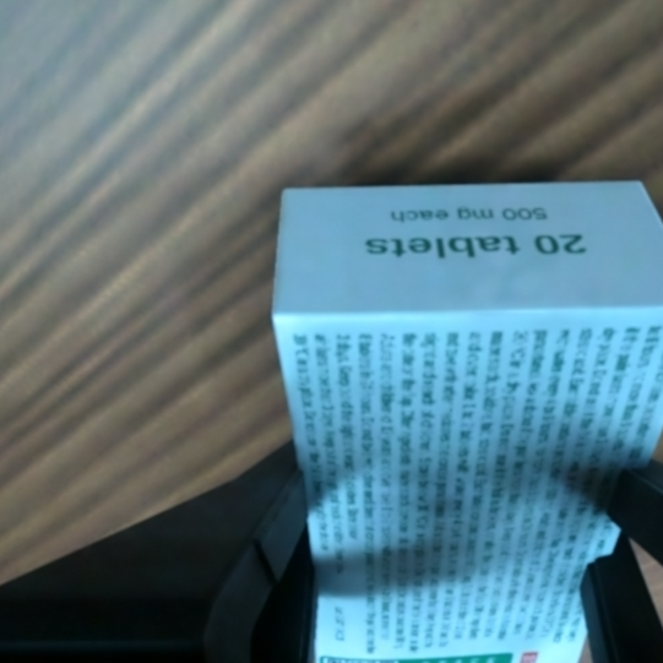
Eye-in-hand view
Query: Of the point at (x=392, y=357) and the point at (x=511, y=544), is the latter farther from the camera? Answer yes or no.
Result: Yes.
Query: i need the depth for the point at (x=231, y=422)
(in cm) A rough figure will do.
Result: The depth is 16cm.
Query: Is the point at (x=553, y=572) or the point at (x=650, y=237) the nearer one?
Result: The point at (x=650, y=237) sits closer.
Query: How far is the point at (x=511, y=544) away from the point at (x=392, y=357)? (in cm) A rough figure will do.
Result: Close to 4cm.
